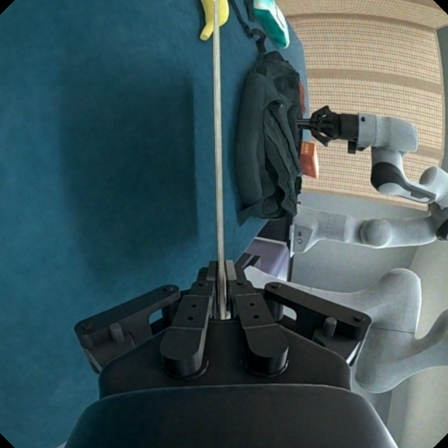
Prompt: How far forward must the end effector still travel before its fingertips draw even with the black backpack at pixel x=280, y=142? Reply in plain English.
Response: In the gripper's forward direction, the gap from the tips to the black backpack at pixel x=280, y=142 measures 28.8cm.

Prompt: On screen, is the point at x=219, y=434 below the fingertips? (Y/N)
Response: Y.

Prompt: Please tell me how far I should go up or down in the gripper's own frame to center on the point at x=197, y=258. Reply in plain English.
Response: The up/down offset of the point at x=197, y=258 from the tool axis, in the gripper's own frame, is 3.4cm down.

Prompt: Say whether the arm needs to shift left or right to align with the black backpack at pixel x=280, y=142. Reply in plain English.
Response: To line up with the black backpack at pixel x=280, y=142, the gripper must shift right.

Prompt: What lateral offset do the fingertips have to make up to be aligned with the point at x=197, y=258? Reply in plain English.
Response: In the left-right direction, the point at x=197, y=258 is displaced from the claw by 3.2cm left.

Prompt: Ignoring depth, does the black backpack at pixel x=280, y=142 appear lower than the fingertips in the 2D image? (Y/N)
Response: N.

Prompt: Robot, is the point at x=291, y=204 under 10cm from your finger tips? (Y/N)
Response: N

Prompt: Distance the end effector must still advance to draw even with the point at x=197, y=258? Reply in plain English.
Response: The approach-axis offset between the TCP and the point at x=197, y=258 is 13.4cm.

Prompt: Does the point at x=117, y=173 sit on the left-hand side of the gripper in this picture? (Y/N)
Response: Y

